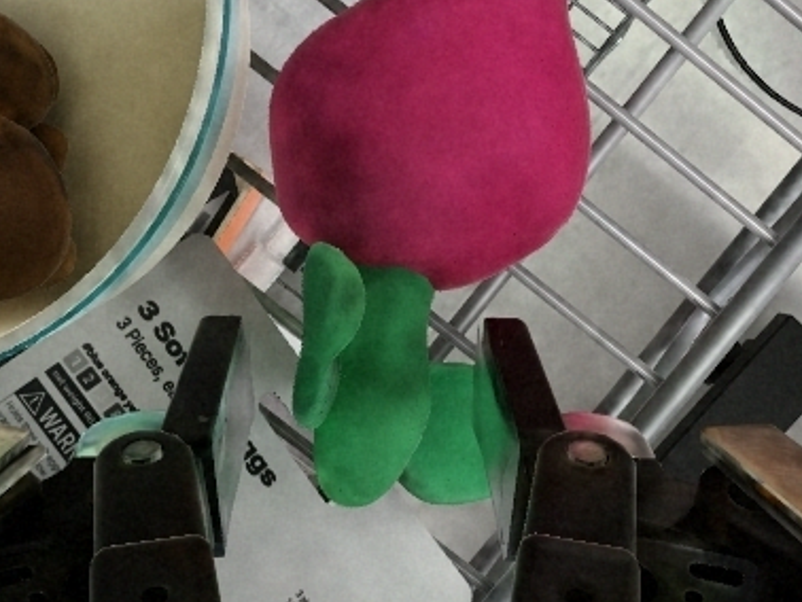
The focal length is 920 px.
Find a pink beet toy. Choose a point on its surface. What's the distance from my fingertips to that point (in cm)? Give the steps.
Where the fingertips would meet: pixel (362, 366), depth ≈ 16.1 cm
Pink beet toy: pixel (425, 107), depth ≈ 15.2 cm
Forward = object depth − fingertip depth = 15.2 − 16.1 = -0.9 cm
Right of the fingertips ≈ 1.0 cm
Down from the fingertips ≈ -4.4 cm
Distance = √(forward² + right² + down²) = √((-0.9)² + 1.0² + (-4.4)²) = 4.6 cm
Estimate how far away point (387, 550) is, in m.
0.20
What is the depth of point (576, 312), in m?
0.20
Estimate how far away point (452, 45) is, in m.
0.15
